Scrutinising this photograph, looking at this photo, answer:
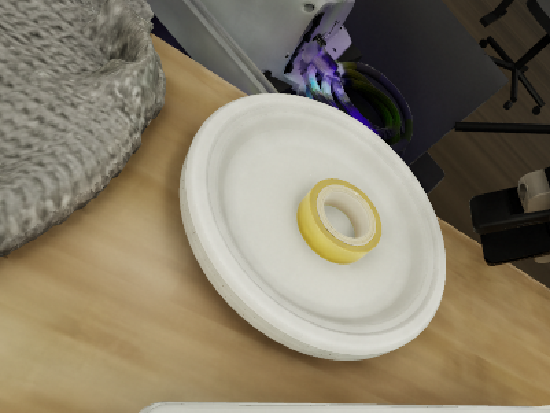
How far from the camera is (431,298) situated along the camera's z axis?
0.22 m

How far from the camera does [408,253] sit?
251 mm

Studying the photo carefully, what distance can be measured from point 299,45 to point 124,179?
29.8cm

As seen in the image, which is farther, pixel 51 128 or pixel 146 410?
pixel 51 128

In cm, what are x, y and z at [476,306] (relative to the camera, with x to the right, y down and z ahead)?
(13.4, 6.6, 27.5)

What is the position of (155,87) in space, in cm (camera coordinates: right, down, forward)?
(-5.6, -5.6, 22.8)

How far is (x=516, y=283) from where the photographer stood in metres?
0.31

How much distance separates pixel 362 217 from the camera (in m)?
0.24

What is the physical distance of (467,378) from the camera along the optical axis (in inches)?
9.39

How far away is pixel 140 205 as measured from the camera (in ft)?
0.69

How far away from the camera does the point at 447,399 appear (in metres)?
0.22

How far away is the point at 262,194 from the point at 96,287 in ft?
0.29

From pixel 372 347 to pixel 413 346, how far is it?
57mm

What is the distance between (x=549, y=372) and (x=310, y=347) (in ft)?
0.65

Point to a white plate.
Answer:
(222, 174)

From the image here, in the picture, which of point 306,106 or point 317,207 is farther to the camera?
point 306,106

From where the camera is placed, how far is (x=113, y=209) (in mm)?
205

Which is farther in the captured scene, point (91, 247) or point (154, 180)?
point (154, 180)
